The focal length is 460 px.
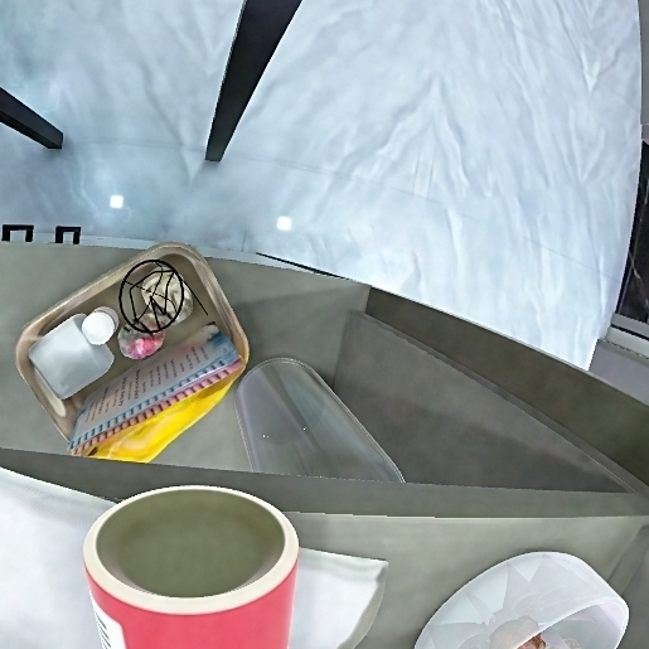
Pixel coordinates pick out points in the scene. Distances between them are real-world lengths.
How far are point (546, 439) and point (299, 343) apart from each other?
1.071ft

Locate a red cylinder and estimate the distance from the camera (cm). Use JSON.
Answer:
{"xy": [226, 613], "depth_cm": 5.1}

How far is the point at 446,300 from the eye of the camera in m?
1.57

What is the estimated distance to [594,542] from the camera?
4.97 inches

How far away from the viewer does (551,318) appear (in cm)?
171.5

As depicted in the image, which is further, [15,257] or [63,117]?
[63,117]

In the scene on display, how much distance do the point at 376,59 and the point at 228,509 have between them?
5.124 ft

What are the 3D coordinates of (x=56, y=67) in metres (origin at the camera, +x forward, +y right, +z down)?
(1.080, -0.720, -0.815)

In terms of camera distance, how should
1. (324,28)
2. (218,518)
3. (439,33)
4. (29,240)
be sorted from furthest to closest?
(439,33) > (324,28) > (29,240) > (218,518)

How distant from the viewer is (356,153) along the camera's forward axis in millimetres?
1385

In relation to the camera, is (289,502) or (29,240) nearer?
(289,502)

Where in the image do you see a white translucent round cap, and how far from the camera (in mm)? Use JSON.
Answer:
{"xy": [503, 616], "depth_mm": 91}

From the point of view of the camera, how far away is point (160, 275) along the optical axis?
1.429 feet

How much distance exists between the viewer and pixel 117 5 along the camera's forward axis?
1.09 m

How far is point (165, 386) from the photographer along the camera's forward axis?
38.7 cm

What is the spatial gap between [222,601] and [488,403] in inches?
9.67

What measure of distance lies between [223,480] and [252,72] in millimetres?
575

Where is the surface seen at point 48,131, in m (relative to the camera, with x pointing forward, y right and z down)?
(0.990, -0.666, -0.542)

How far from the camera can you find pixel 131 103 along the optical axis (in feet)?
3.85
